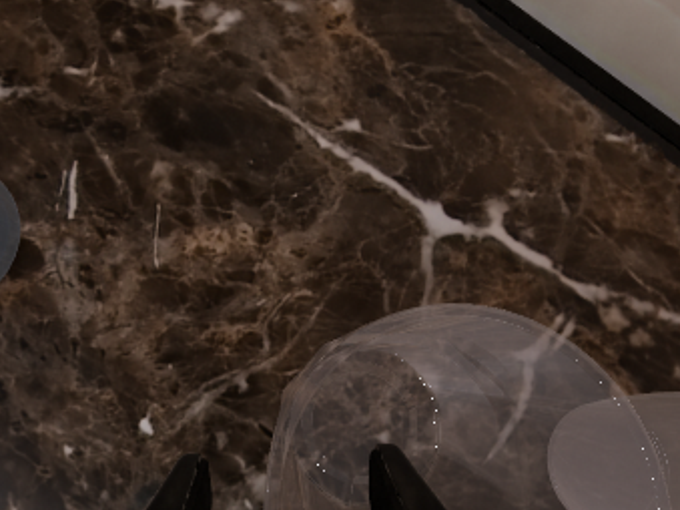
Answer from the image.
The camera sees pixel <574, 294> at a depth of 21.2 centimeters.
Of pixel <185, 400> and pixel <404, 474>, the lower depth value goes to pixel <404, 474>.
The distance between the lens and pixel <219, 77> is 19.4 centimeters.
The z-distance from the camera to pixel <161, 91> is 18.7 centimeters.
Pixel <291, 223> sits 19.0 centimeters from the camera.
